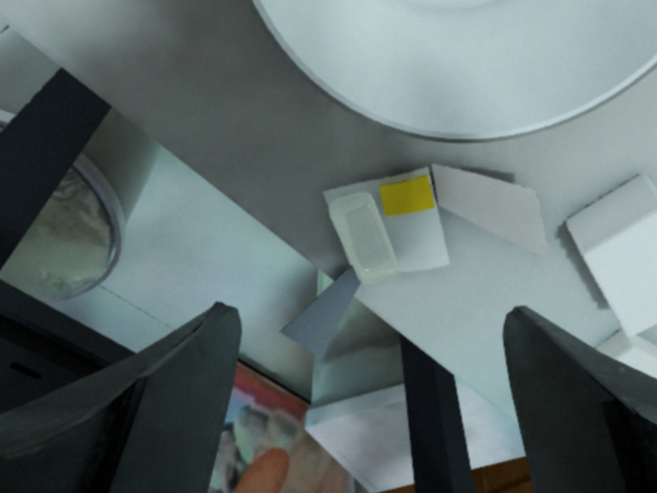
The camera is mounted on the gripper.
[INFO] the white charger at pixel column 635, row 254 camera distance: 22 centimeters.
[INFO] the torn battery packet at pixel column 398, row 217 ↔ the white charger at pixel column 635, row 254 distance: 10 centimeters.
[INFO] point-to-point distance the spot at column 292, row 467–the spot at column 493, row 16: 105 centimeters.
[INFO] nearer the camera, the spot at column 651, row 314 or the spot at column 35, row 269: The spot at column 651, row 314.
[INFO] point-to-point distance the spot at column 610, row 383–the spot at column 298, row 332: 19 centimeters.
